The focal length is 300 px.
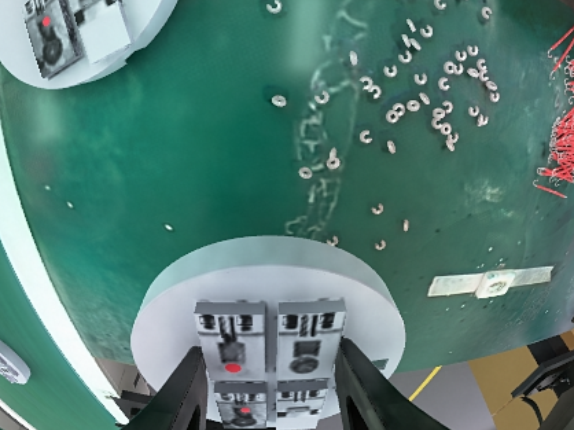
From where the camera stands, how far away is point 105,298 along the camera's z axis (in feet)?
0.581

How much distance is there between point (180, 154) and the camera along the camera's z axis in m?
0.130

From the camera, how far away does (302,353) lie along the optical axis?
0.298ft

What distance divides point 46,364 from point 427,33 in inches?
17.67

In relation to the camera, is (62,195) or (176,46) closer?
(176,46)

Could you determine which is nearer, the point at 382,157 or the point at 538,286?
the point at 382,157

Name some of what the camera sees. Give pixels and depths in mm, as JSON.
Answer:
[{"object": "white block", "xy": [492, 280], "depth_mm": 179}, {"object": "white round disc", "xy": [4, 356], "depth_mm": 221}]

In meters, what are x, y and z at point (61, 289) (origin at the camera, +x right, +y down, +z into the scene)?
(-0.163, 0.055, 0.173)

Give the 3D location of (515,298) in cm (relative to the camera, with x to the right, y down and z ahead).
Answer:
(19.8, 7.3, 20.4)

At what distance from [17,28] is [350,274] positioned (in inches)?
6.62

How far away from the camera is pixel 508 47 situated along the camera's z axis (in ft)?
0.350

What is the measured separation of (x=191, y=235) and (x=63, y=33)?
4.52 inches

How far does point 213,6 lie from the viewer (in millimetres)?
98

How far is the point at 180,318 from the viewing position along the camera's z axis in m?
0.087

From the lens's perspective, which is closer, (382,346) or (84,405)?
(382,346)

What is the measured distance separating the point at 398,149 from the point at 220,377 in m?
0.123

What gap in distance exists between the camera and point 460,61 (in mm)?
110

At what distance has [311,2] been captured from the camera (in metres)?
0.100
